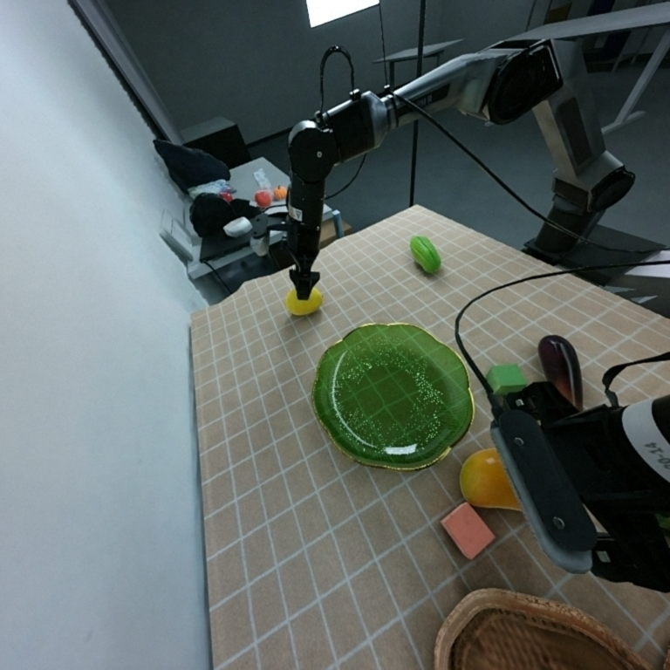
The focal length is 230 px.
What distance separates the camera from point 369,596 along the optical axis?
0.254 m

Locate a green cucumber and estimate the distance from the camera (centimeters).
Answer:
(429, 261), 51.7 centimeters

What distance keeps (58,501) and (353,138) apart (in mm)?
506

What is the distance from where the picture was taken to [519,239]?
1638 millimetres

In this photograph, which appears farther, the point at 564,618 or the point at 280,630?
the point at 280,630

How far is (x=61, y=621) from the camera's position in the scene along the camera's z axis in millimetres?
181

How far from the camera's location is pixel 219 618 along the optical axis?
10.59 inches

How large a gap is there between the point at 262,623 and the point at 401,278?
60.6 centimetres

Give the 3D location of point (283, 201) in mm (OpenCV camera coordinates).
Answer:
(-244, -629, 1063)

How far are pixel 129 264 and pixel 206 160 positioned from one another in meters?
1.227

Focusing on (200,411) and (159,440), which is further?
(200,411)

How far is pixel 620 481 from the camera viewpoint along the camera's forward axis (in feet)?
0.475

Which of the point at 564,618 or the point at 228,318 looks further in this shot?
the point at 228,318

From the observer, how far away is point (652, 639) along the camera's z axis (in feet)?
0.672

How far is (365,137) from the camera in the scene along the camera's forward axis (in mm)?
293

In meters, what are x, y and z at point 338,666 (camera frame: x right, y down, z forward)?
(0.003, 0.338, 0.231)

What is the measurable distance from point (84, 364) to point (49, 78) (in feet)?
2.930

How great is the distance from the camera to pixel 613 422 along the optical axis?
15.6 cm

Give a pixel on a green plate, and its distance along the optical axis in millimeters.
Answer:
(383, 421), 359 millimeters
